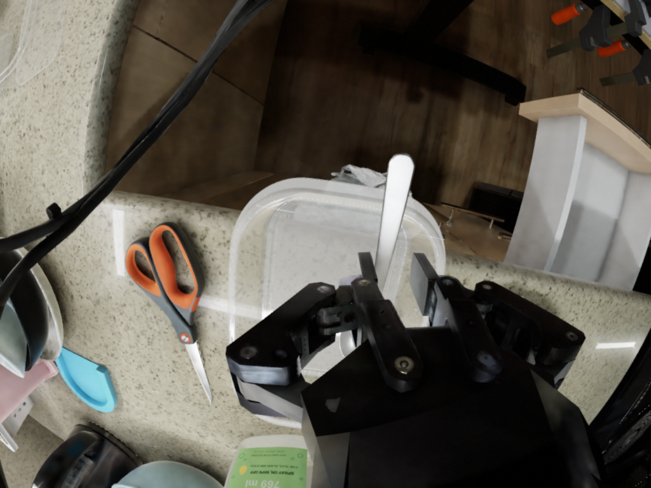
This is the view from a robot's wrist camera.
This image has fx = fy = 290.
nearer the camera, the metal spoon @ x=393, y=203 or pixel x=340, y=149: The metal spoon @ x=393, y=203
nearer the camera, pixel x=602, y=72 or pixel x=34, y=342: Pixel x=34, y=342
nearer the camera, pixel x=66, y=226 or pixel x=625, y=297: Pixel x=66, y=226
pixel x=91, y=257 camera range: 0.236 m
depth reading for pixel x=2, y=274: 0.167 m
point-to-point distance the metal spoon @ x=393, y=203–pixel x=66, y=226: 0.154 m
